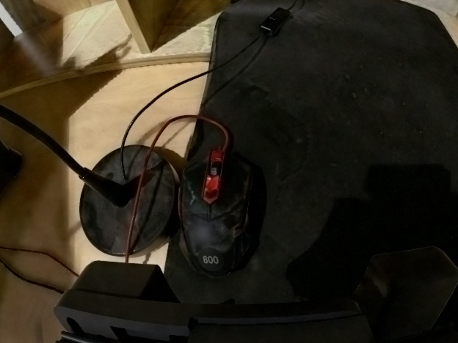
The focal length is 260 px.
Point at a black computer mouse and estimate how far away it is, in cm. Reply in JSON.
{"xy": [216, 182], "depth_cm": 21.7}
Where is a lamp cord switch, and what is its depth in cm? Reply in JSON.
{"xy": [270, 23], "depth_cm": 27.4}
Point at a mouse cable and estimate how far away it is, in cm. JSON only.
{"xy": [135, 209], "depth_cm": 21.0}
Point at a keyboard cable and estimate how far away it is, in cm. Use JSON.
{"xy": [38, 284], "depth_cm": 21.9}
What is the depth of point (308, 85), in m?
0.28
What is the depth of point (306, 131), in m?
0.27
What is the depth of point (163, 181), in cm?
23.5
